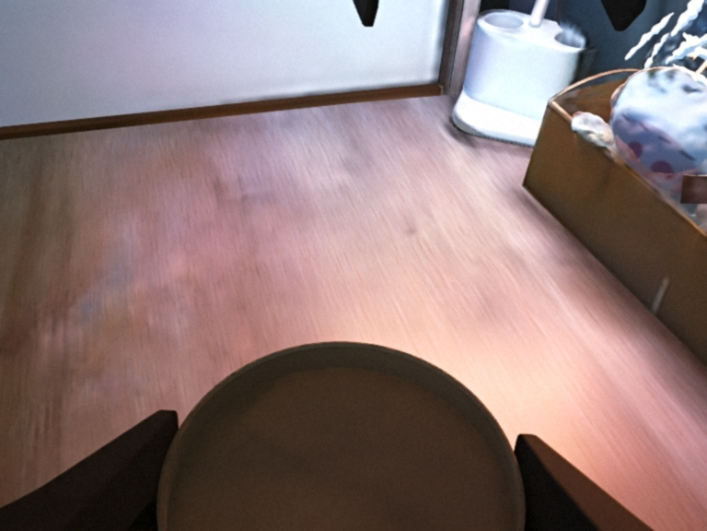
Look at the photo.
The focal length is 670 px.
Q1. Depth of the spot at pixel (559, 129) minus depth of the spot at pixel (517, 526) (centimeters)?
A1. The gap is 36.5 cm.

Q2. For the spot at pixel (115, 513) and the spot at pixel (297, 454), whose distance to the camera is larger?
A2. The spot at pixel (297, 454) is the more distant one.

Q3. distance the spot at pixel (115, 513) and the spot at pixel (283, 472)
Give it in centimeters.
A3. Approximately 3.2 cm.

